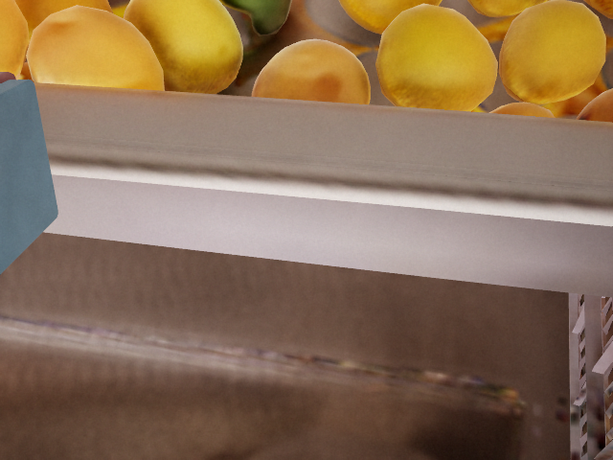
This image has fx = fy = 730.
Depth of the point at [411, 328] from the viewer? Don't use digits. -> Six hundred fifty-one millimetres
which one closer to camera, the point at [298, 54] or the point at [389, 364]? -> The point at [298, 54]
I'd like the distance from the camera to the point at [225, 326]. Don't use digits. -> Six hundred sixty-five millimetres
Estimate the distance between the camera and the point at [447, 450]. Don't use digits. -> Five hundred ninety-four millimetres
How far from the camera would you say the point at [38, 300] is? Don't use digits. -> Six hundred ninety-three millimetres
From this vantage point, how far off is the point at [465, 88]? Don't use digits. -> Two hundred thirty-four millimetres
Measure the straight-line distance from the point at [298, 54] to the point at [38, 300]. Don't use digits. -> Five hundred thirty-three millimetres
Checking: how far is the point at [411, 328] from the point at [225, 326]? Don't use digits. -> One hundred sixty-seven millimetres
